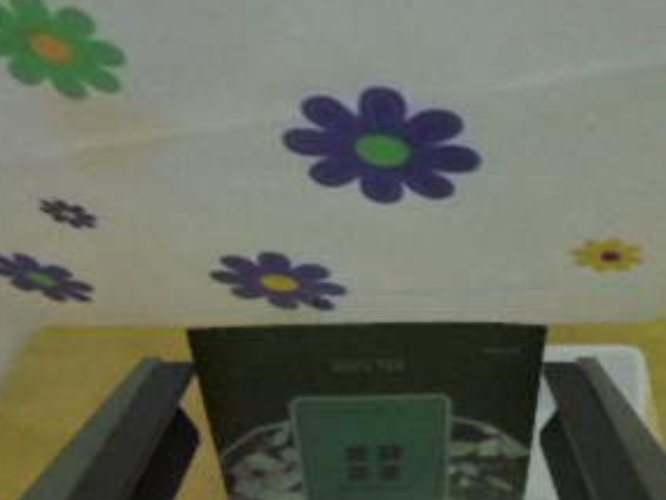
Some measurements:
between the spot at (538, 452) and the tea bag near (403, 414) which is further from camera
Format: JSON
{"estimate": "spot at (538, 452)"}
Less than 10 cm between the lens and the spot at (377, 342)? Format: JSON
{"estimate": false}
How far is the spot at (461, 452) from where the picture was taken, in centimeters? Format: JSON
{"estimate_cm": 20.0}
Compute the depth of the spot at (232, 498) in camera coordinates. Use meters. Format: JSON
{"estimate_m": 0.218}
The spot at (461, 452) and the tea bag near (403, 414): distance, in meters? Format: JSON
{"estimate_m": 0.021}
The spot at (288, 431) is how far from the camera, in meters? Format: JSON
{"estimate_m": 0.197}
